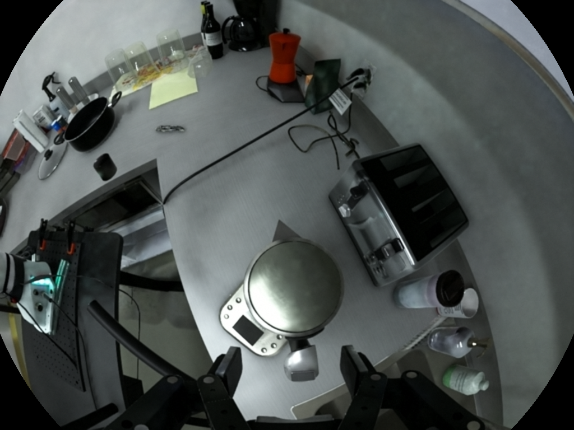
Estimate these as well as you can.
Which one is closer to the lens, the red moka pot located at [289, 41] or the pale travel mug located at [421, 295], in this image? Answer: That would be the pale travel mug.
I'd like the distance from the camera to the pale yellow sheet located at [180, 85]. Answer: I'd estimate 71.2 cm.
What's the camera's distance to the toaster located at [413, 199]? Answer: I'd say 35.8 cm.
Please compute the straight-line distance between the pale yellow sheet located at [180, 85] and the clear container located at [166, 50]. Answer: Straight line: 19.9 cm.
